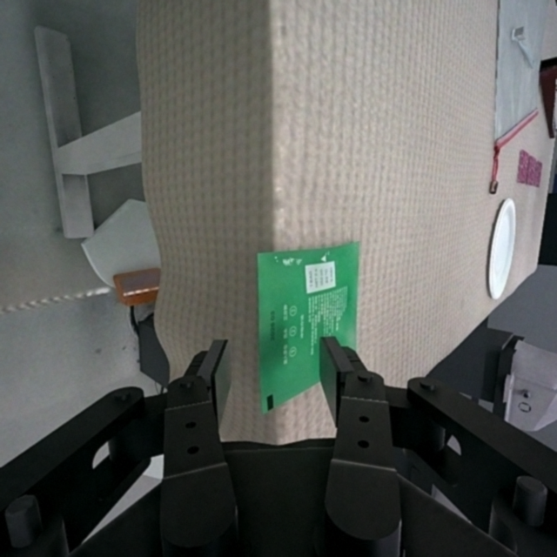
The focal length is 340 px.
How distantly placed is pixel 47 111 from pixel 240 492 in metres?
0.857

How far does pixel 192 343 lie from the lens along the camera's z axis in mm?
255

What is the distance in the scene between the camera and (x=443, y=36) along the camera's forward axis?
0.968ft

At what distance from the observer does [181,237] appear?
253mm

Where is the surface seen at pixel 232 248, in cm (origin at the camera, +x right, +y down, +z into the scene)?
(-2.8, -1.9, 20.8)

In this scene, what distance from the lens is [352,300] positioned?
22.9 centimetres

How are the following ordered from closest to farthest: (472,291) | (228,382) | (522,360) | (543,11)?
(228,382)
(472,291)
(543,11)
(522,360)

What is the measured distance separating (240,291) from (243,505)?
0.491 ft

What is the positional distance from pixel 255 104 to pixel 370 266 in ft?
0.450

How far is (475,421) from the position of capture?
0.285 ft

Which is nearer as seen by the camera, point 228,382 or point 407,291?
point 228,382

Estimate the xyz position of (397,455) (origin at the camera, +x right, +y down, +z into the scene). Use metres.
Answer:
(0.147, 0.219, 0.417)

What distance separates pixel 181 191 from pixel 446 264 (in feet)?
0.983

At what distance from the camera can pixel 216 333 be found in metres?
0.232

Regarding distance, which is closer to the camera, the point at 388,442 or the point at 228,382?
the point at 388,442

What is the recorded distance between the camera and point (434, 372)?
86.9 cm

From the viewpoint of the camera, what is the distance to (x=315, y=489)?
0.224ft
